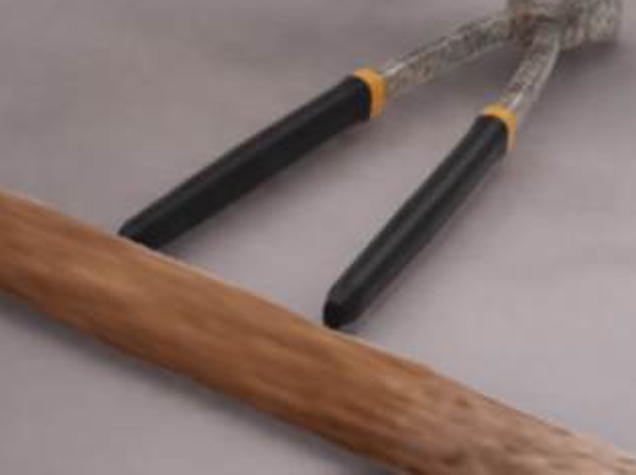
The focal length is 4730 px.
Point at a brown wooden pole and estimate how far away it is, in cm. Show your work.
Position in the image: (9, 246)
Endpoints: (248, 405), (289, 308)
Size in the image = sqrt((289 - 248)^2 + (405 - 308)^2) = 105 px
Physical size: about 2.5 cm
Distance from the camera = focal length * physical size / size in the image = 4730 * 2.5 / 105 = 112.6 cm
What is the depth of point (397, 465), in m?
1.082
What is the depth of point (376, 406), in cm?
108.2
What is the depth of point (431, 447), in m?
1.074
